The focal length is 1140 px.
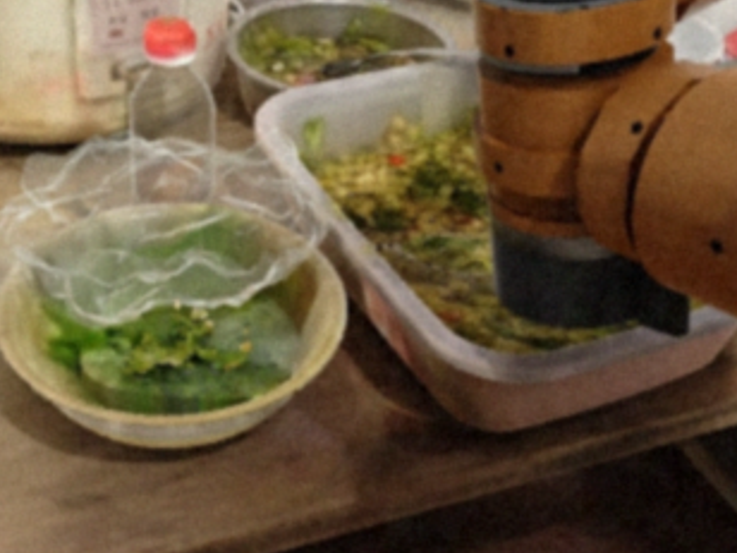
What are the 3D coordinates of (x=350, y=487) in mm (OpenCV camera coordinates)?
(-10, 103, 562)

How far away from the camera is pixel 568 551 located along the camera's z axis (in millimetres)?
1329

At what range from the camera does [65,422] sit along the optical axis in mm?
580

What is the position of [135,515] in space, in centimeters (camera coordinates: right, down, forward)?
(-11.1, 11.3, 53.6)

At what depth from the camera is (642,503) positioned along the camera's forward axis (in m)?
1.398

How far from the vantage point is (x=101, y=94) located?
73.6 centimetres

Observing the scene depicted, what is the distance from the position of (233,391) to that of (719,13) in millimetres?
522

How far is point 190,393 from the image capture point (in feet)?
1.845

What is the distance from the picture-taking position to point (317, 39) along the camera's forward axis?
884mm

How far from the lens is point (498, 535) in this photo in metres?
1.340

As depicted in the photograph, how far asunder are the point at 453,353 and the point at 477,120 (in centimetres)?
11.6

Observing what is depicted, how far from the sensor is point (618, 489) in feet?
4.635

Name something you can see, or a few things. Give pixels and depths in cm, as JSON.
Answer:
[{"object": "yellow bowl", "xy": [34, 348], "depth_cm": 56.8}]

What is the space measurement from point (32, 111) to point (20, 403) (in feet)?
0.759
